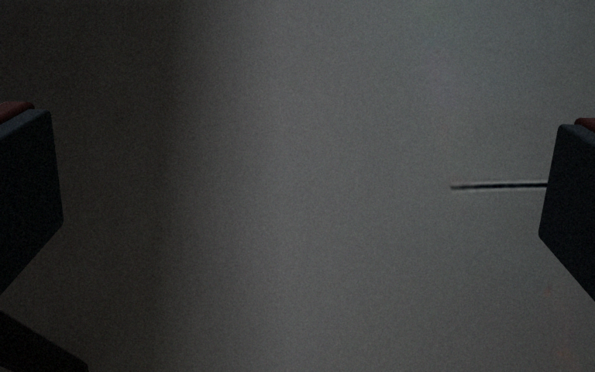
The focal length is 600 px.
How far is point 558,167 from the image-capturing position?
0.09m

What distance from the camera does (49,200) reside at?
92mm

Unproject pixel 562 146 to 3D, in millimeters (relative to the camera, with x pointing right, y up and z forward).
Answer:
(40, 6, 91)

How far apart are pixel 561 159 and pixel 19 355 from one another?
53.0 cm

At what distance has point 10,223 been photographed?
0.08 meters

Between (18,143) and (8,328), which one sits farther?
(8,328)

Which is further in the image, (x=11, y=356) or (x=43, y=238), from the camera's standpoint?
(x=11, y=356)

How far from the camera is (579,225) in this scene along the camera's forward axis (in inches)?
3.34

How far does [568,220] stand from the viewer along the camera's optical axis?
88 millimetres

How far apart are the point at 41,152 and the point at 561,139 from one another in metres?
0.08

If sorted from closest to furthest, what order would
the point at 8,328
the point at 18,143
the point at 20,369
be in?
the point at 18,143
the point at 8,328
the point at 20,369

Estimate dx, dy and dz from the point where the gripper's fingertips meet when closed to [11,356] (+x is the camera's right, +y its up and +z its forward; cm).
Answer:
(-24.3, -15.0, 39.6)

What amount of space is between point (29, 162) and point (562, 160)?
0.258ft

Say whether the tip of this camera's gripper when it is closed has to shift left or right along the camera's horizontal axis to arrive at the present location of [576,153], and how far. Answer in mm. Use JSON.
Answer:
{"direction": "right", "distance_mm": 39}

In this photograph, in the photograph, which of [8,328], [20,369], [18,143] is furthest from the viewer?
[20,369]

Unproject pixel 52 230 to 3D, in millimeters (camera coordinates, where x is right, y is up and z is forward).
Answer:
(-38, -7, 93)

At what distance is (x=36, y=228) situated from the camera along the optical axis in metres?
0.09

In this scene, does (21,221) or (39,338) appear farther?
(39,338)

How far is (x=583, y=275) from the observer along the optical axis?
0.273 feet

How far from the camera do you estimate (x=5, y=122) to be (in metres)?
0.08

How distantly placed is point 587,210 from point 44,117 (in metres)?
0.08

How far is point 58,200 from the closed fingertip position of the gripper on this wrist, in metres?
0.04

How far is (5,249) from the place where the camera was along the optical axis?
0.08 m

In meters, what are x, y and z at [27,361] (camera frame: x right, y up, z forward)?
(-0.243, -0.158, 0.537)

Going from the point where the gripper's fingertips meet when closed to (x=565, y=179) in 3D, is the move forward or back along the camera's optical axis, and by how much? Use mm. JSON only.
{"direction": "back", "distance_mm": 19}

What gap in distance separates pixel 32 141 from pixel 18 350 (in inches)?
19.31
